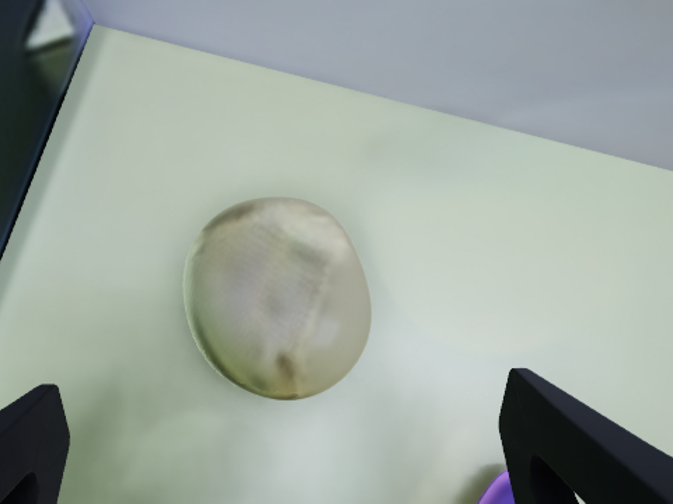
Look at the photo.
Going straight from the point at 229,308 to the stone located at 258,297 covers 0.8cm.
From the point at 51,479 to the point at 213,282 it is 6.6cm.
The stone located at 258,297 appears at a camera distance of 15.6cm.
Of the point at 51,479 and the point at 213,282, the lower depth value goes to the point at 51,479.
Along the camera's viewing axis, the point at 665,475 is 7.4cm out.
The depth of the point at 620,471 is 7.7cm.
